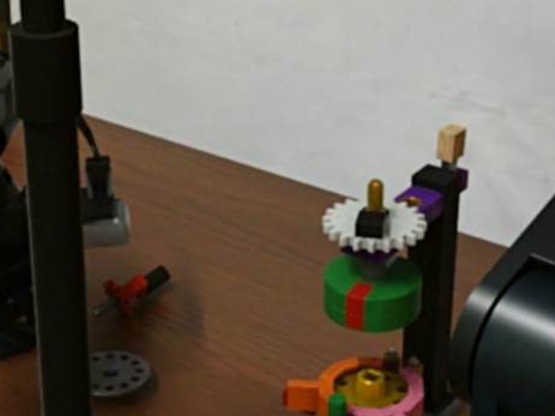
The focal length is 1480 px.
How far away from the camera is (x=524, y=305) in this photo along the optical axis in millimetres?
571

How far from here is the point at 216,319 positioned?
4.524 feet

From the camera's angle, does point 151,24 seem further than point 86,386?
Yes

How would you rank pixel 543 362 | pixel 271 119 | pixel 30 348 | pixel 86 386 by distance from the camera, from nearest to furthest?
1. pixel 543 362
2. pixel 86 386
3. pixel 30 348
4. pixel 271 119

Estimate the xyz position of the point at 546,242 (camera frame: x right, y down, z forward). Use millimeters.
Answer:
(107, 14, 591)

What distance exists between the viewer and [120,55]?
1747 millimetres

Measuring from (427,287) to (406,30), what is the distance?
41.2 cm

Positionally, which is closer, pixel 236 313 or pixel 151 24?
pixel 236 313

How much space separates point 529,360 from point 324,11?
1.025 metres

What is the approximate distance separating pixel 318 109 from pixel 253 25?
117 millimetres

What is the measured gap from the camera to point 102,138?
175.0 cm

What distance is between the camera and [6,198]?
3.824 ft

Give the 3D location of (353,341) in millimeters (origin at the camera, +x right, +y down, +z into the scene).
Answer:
(69, 121, 1348)

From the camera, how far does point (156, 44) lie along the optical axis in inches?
67.21

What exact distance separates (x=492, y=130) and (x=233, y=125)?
33.3 centimetres

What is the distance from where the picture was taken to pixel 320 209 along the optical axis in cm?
158.8

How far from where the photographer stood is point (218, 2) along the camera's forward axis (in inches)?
64.21
